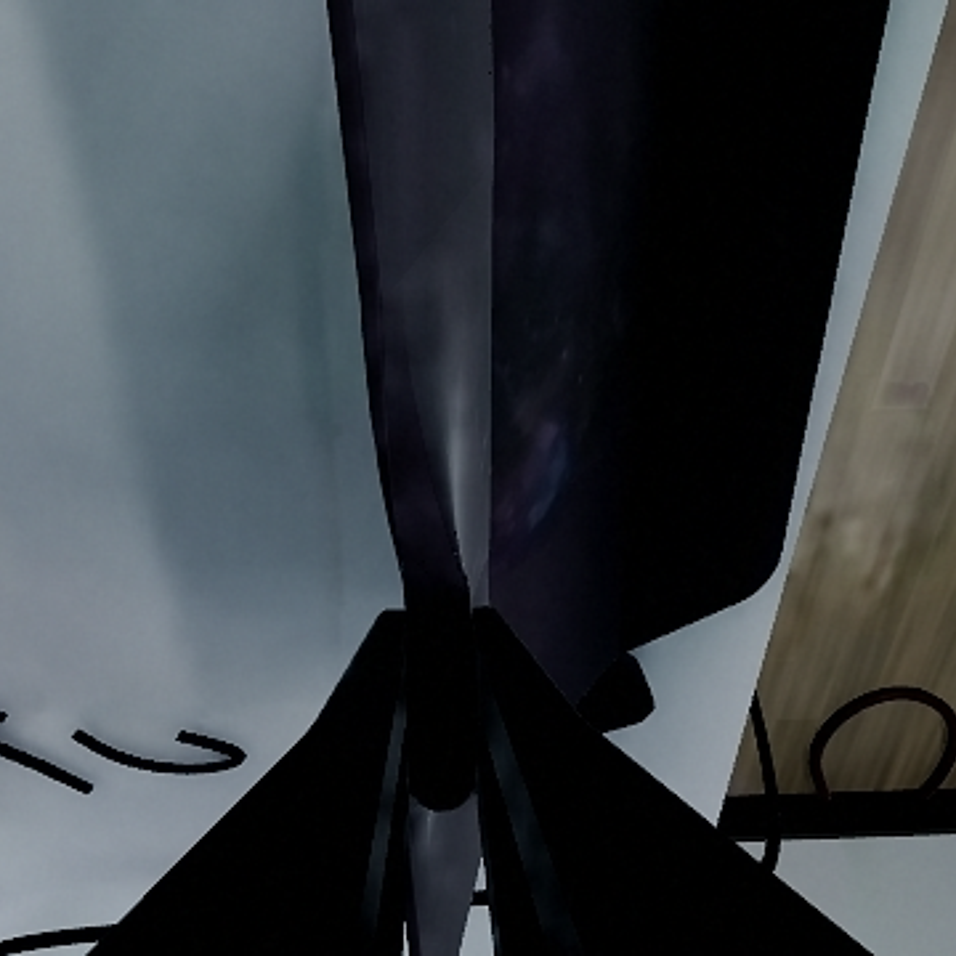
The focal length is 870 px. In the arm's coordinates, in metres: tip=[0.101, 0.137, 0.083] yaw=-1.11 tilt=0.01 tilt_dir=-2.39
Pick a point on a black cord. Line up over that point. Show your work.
Black cord: pixel (763, 739)
Where the gripper would land: (417, 260)
Offset right in the image ≈ 0.178 m
Offset up in the image ≈ -0.285 m
Image right, in the arm's axes = (cos(yaw), sin(yaw)) = (cos(-1.11), sin(-1.11)) = (0.445, -0.896)
Image up, in the arm's axes = (-sin(yaw), cos(yaw)) = (0.896, 0.445)
Move = offset right × image right + offset up × image up = 0.178 × (0.445, -0.896) + (-0.285) × (0.896, 0.445) = (-0.176, -0.286) m
Goal = tip + move = (0.101, 0.137) + (-0.176, -0.286) = (-0.075, -0.149) m
Length of the move = √((-0.176)² + (-0.286)²) = 0.336 m
Lined up already (within 0.02 m)? 0.336 ≥ 0.02, so no
